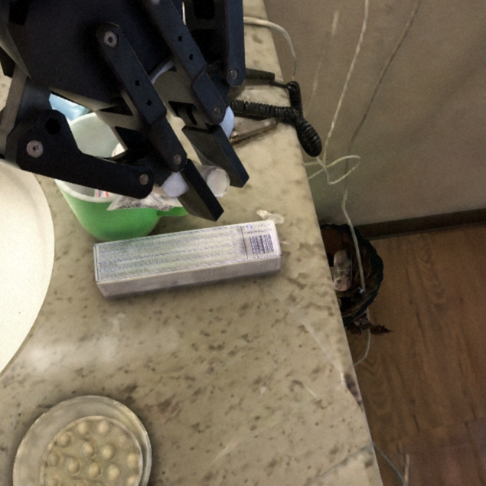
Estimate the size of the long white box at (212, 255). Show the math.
True span ~ 14.4 cm
Edges: (94, 272), (280, 246)
Apparent span = sqrt((280 - 94)**2 + (272 - 246)**2) = 188 px
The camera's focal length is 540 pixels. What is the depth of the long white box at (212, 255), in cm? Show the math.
Depth = focal length * true span / apparent span = 540 * 14.4 / 188 = 41.4 cm
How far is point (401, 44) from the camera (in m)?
0.69
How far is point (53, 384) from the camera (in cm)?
40.5
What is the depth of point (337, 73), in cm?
79.9
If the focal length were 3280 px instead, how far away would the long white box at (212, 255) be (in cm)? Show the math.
Depth = focal length * true span / apparent span = 3280 * 14.4 / 188 = 251.2 cm
